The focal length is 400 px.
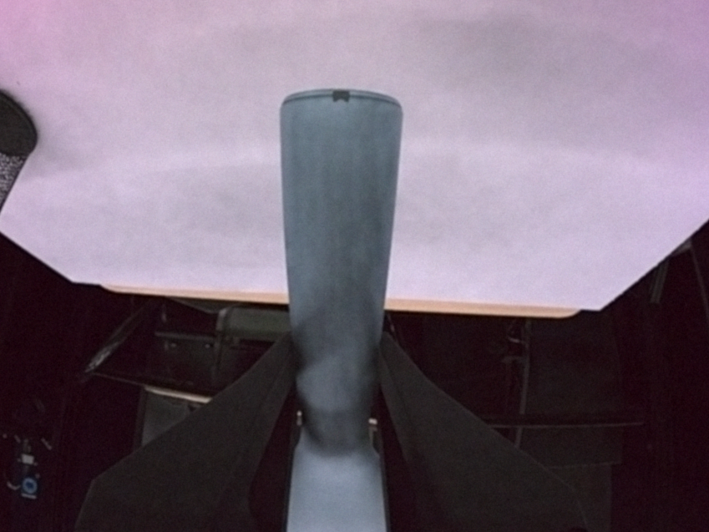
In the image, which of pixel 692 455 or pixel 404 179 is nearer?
pixel 404 179

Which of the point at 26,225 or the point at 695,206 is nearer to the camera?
the point at 695,206

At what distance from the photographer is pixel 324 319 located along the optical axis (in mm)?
93

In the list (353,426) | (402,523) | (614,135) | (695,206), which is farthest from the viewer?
(695,206)

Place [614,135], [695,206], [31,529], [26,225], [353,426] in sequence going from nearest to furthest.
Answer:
1. [353,426]
2. [614,135]
3. [695,206]
4. [26,225]
5. [31,529]

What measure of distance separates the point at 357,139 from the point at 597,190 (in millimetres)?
239

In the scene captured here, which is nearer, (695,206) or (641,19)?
(641,19)

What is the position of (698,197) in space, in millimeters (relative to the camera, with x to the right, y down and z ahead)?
(264, -57, 221)

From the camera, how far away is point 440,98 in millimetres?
200

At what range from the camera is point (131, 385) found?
1.301 metres

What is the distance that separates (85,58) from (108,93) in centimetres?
3.1

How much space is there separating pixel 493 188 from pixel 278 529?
24.9 cm

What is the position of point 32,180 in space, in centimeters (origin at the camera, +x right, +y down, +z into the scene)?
(-30.8, -8.6, 28.6)

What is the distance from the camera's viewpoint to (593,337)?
137.0cm

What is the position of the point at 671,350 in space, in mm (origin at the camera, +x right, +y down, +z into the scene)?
(1211, 304, 1146)

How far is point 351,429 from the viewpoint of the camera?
0.335ft

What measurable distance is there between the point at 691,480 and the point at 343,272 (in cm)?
158.8

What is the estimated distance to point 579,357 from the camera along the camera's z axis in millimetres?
1342

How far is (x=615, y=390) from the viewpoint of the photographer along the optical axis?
126.4cm

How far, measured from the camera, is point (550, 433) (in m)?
1.235

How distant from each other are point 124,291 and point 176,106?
0.537 m

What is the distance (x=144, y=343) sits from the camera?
137.6 centimetres

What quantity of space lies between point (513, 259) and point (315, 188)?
12.34 inches
